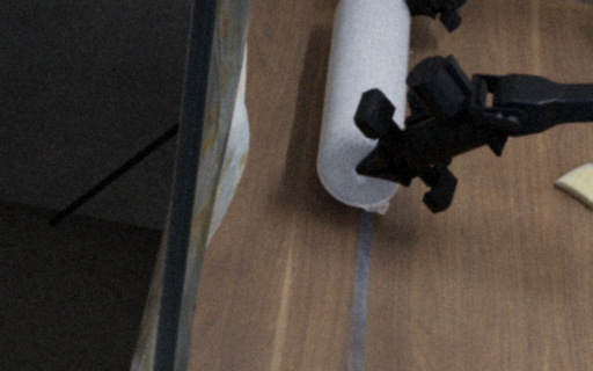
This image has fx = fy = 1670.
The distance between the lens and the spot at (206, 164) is 211cm.
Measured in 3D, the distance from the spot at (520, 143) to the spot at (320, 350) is 58cm.
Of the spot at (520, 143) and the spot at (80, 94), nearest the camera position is the spot at (520, 143).
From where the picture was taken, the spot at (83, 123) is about 339cm away.
